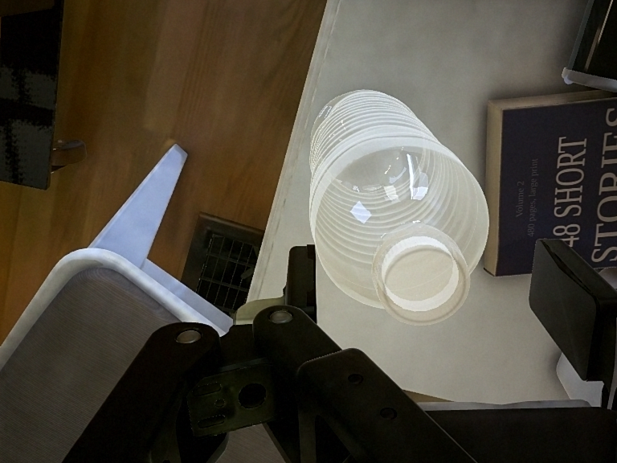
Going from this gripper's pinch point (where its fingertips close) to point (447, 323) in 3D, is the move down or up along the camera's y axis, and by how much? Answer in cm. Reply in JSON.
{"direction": "down", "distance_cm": 5.3}

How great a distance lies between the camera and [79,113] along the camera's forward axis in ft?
3.164

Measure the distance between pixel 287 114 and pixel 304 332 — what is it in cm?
88.4

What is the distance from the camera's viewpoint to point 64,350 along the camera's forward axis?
1.850 feet

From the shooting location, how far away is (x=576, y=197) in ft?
1.079

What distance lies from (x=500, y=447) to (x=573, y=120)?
27.2 cm

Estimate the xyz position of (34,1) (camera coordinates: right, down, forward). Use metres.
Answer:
(-0.338, -0.285, 0.707)

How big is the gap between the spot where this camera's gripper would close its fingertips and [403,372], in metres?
0.257

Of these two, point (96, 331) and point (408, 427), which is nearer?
point (408, 427)

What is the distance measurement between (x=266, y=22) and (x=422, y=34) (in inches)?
25.34

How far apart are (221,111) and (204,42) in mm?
113

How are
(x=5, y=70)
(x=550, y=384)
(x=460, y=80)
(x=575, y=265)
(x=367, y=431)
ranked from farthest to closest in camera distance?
(x=5, y=70) > (x=550, y=384) > (x=460, y=80) > (x=575, y=265) > (x=367, y=431)

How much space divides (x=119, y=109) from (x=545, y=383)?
2.629ft

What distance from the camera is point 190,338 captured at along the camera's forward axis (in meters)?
0.112

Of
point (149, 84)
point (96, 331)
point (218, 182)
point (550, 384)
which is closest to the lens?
point (550, 384)

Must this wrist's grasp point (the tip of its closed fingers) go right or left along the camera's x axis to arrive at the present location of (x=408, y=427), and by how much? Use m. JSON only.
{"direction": "left", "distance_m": 0.019}

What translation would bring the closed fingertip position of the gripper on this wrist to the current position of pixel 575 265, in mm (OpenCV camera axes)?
(33, -2, -28)

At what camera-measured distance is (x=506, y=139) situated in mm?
316

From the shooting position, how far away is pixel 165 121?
97.1 centimetres

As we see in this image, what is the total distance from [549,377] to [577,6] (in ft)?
0.810

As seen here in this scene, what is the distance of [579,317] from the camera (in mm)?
134

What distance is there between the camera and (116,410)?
9.2 centimetres

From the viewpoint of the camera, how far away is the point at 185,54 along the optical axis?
0.930 m

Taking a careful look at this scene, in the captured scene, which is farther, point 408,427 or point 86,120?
point 86,120

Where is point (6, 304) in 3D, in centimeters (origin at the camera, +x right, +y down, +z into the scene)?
(-58.0, 14.0, 109.9)

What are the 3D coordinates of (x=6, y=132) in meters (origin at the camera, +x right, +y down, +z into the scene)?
(-0.448, -0.147, 0.847)

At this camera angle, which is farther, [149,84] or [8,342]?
[149,84]
